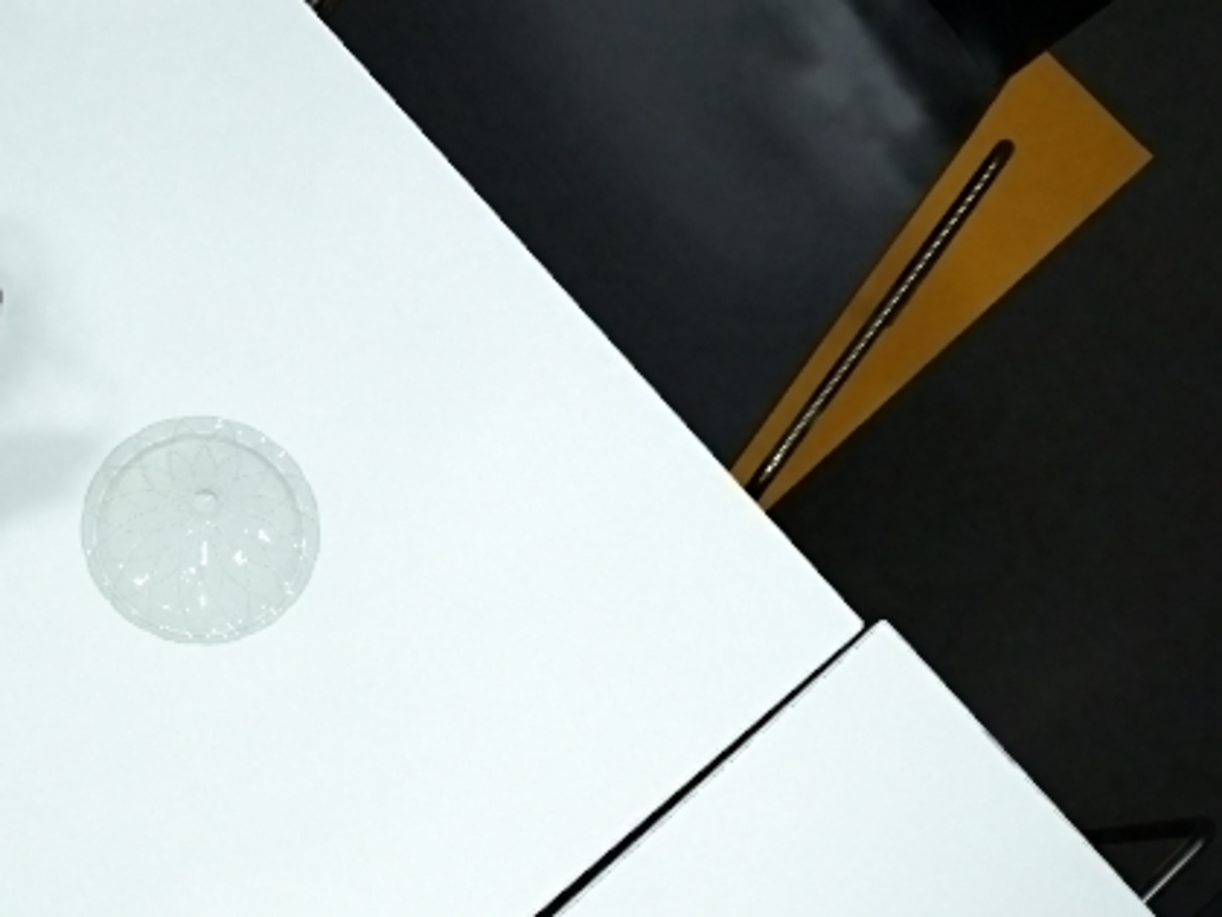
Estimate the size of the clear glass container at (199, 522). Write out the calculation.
True span ≈ 12.5 cm
Edge pixels: (82, 531), (320, 531)
Span in the image = 320 − 82 = 238 px
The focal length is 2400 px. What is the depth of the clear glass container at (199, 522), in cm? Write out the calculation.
Distance from the camera = focal length × true span ÷ span in the image = 2400 × 12.5 ÷ 238 = 126.1 cm
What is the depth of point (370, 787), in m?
1.252
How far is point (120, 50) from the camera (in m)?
1.345
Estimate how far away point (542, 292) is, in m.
1.334
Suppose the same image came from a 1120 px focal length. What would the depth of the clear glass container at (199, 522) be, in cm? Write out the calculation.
Distance from the camera = focal length × true span ÷ span in the image = 1120 × 12.5 ÷ 238 = 58.8 cm
